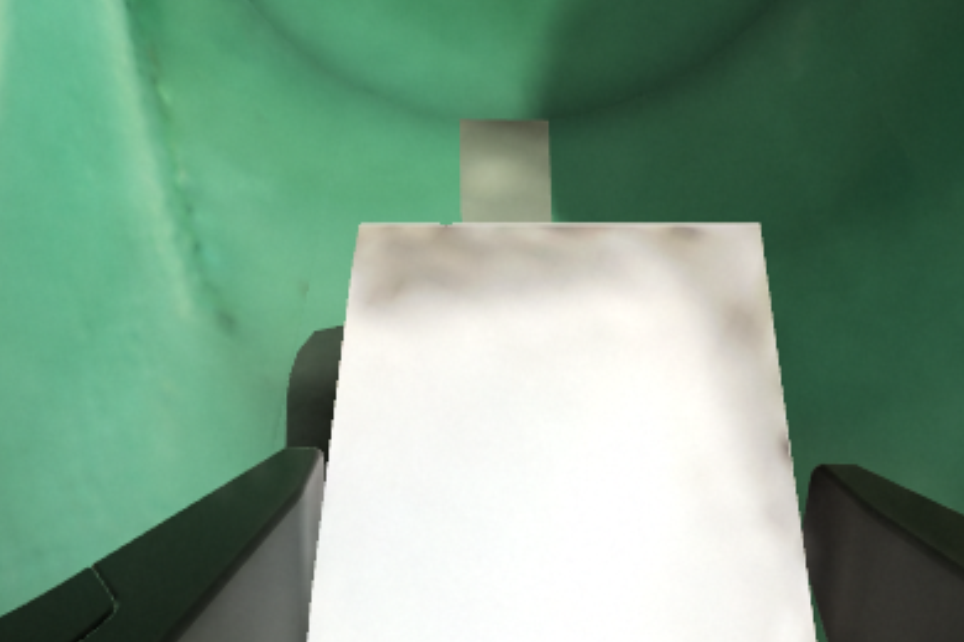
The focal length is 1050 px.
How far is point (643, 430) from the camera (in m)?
0.106
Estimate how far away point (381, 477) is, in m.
0.105
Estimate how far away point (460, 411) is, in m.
0.107
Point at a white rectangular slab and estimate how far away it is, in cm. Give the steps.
Pixel: (505, 549)
Edge pixels: (329, 467), (795, 490)
Size in pixels = √((795 − 329)² + (490 − 467)²) = 467 px
Actual size ≈ 4.8 cm
Distance from the camera = focal length × actual size ÷ size in pixels = 1050 × 4.8 ÷ 467 = 10.8 cm
